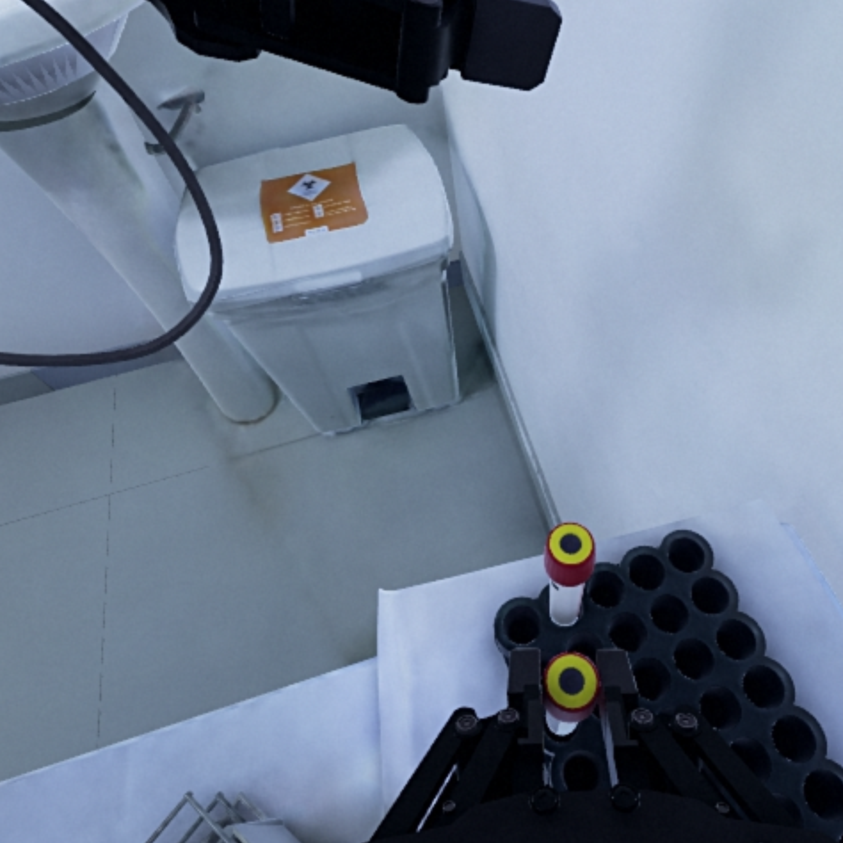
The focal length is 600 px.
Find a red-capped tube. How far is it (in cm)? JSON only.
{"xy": [573, 543], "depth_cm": 18.5}
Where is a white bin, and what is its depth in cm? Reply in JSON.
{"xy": [370, 340], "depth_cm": 98.8}
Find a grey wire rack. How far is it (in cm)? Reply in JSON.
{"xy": [262, 840], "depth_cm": 19.1}
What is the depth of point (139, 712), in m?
0.974
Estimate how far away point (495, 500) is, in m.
1.144
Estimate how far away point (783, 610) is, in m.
0.252
